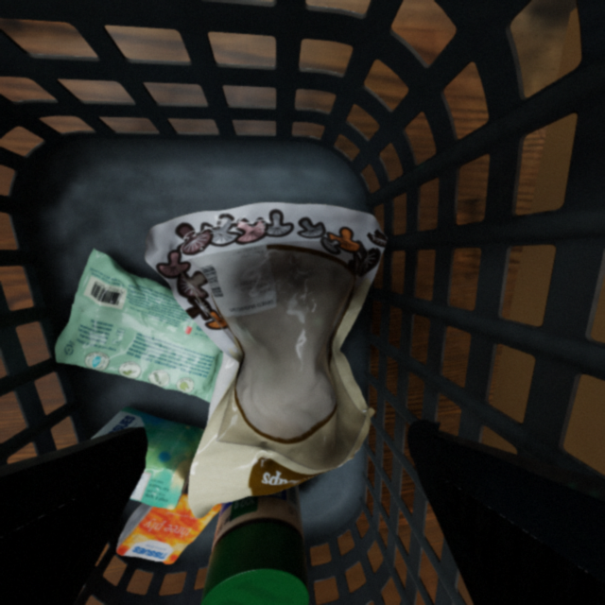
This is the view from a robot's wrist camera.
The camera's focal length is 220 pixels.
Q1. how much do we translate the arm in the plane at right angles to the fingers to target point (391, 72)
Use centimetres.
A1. right by 8.1 and up by 23.5

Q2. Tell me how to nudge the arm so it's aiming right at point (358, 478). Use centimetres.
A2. right by 6.3 and down by 13.7

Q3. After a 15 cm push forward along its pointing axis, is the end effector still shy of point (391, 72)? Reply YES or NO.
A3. NO

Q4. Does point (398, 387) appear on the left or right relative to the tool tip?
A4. right

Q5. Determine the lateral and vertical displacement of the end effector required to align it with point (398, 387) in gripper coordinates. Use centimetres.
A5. right by 7.0 and down by 1.2

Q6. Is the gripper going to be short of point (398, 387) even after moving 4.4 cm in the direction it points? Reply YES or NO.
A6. YES

